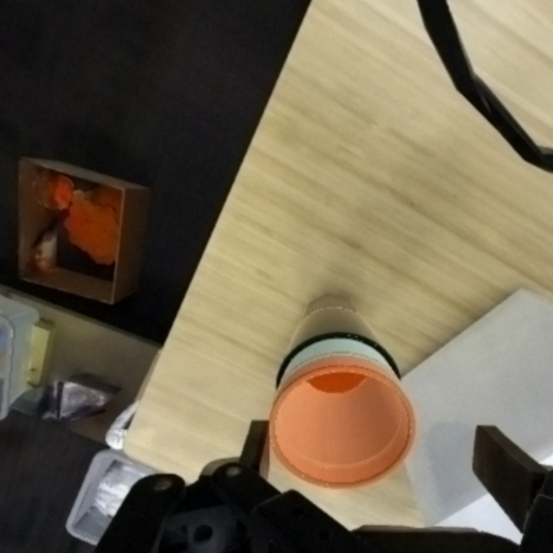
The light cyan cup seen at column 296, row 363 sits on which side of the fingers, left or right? Left
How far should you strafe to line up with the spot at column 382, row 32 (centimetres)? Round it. 3 centimetres to the right
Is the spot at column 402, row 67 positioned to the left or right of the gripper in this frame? Right
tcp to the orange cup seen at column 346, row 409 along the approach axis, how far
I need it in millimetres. ~86 millimetres
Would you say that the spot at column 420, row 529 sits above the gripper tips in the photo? No
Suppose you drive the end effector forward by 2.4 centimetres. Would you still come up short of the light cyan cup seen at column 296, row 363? Yes
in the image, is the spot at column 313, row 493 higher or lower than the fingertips Lower
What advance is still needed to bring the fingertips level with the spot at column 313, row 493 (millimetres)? ~232 millimetres
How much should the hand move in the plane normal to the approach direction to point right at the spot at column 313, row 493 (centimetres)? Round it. 2 centimetres to the left; 19 centimetres down
